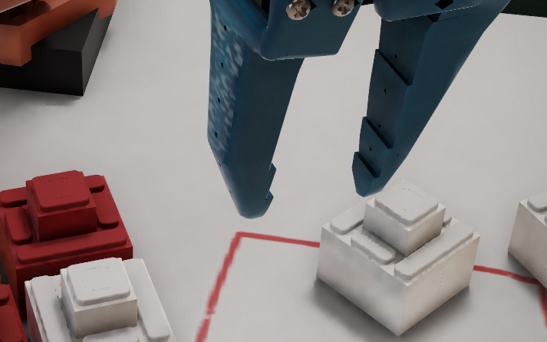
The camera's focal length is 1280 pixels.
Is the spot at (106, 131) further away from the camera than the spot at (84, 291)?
Yes.
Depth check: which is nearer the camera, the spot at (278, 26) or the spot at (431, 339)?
The spot at (278, 26) is closest.
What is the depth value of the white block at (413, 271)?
About 34.5 cm from the camera.
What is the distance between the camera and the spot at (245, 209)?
Somewhere near 31.4 cm.
